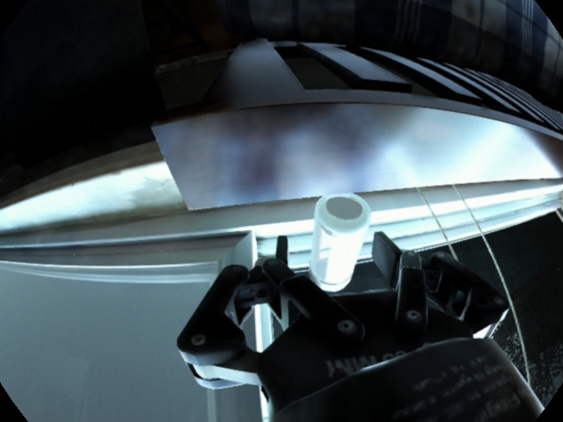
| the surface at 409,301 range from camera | 7.2cm |
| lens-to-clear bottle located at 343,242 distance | 15.4cm |
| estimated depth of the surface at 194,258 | 19.8cm |
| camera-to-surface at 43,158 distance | 30.5cm |
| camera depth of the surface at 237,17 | 27.0cm |
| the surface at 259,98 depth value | 10.1cm |
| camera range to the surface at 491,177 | 14.2cm |
